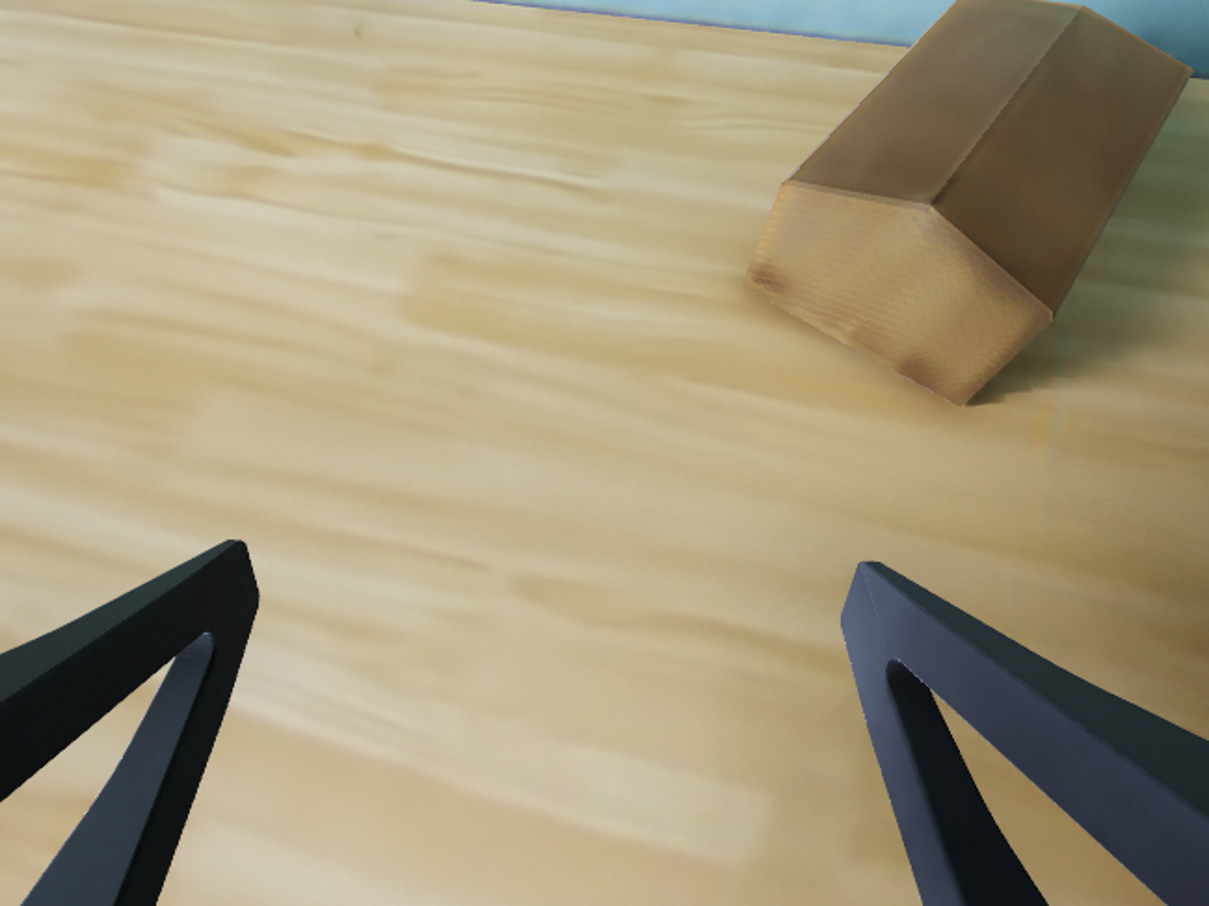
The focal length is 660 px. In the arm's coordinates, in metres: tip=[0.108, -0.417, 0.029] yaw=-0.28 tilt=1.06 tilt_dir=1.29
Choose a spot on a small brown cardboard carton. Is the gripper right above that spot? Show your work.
Small brown cardboard carton: pixel (1007, 168)
Spot straight below the gripper: (544, 670)
Gap right in the image ≈ 0.136 m
Gap up in the image ≈ 0.138 m
Image right, in the arm's axes = (cos(yaw), sin(yaw)) = (cos(-0.28), sin(-0.28)) = (0.961, -0.276)
Image up, in the arm's axes = (-sin(yaw), cos(yaw)) = (0.276, 0.961)
Move = gap right · image right + gap up · image up = 0.136 · (0.961, -0.276) + 0.138 · (0.276, 0.961) = (0.169, 0.095) m
Target = tip + move = (0.108, -0.417) + (0.169, 0.095) = (0.277, -0.322) m
Length of the move = √(0.169² + 0.095²) = 0.194 m
Lined up (within 0.02 m)? 0.194 ≥ 0.02, so no
